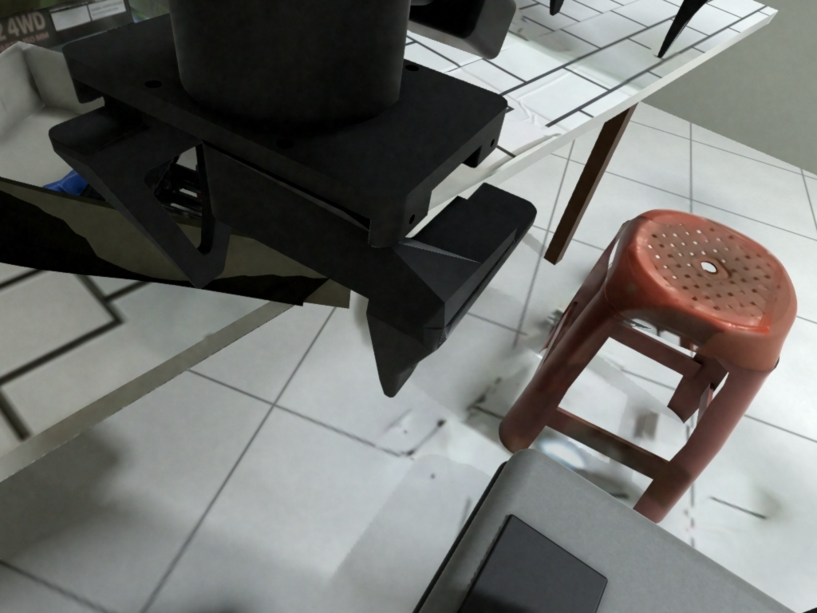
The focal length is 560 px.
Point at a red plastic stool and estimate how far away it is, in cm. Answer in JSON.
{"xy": [675, 306], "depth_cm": 75.5}
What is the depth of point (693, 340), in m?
0.765
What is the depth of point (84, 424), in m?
0.304
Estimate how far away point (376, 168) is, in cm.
12.3
